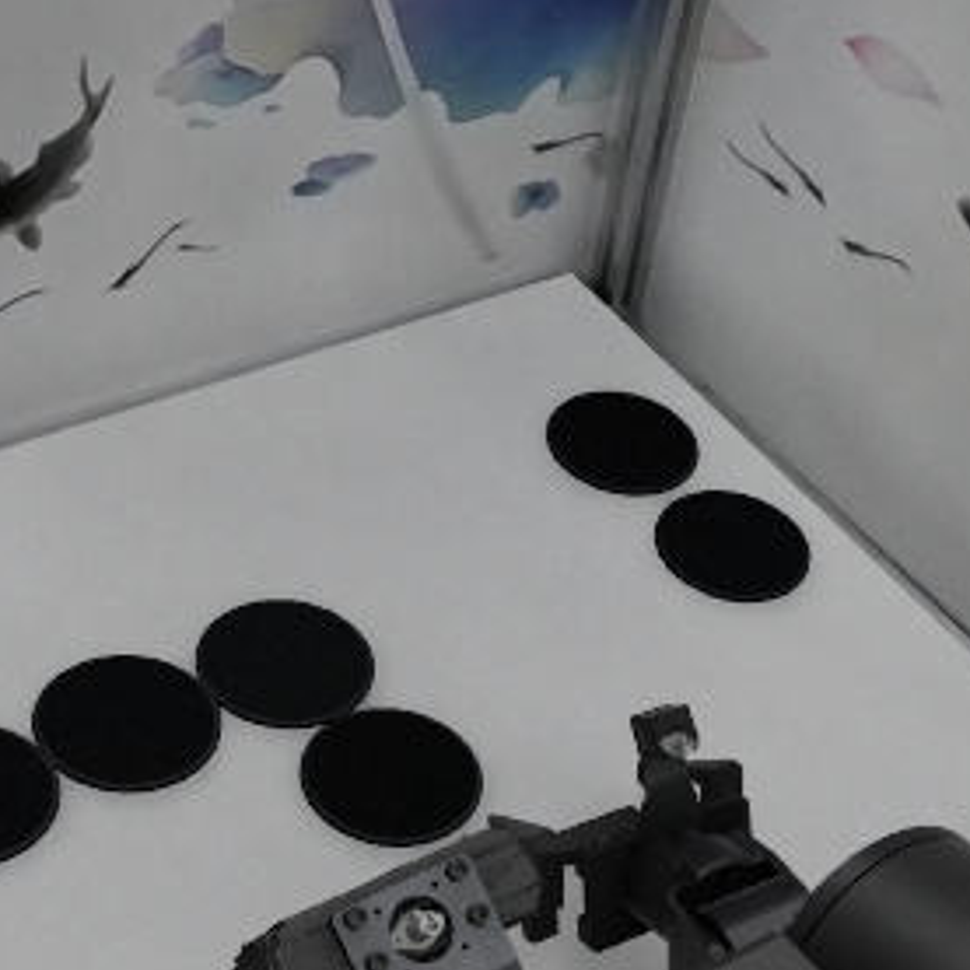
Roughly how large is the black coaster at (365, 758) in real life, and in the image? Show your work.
Physical size ~ 11.3 cm
Opposite edges: (298, 777), (482, 777)
Size in the image = 482 - 298 = 184 px
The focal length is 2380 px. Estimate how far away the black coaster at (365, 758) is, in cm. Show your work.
Distance from the camera = focal length * physical size / size in the image = 2380 * 11.3 / 184 = 146.2 cm
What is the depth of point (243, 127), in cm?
157.1
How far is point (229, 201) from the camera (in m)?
1.606
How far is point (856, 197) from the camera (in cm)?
168.0
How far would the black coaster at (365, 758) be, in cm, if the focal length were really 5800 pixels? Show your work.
Distance from the camera = focal length * physical size / size in the image = 5800 * 11.3 / 184 = 356.2 cm
